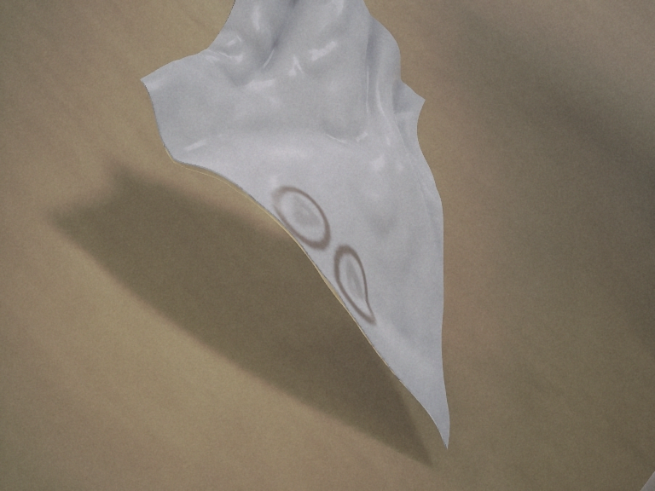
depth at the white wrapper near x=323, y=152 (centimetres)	55.7
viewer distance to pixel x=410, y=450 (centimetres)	54.3
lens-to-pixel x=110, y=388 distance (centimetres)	48.3
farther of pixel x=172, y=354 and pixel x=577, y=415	pixel x=577, y=415
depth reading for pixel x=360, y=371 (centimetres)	56.1
